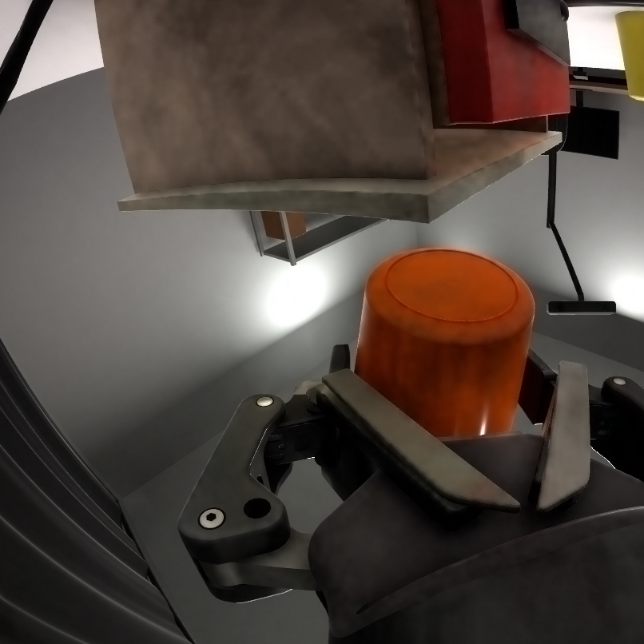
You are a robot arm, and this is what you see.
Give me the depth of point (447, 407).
11.1 cm
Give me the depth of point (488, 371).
10.4 cm
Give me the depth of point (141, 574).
114.6 cm
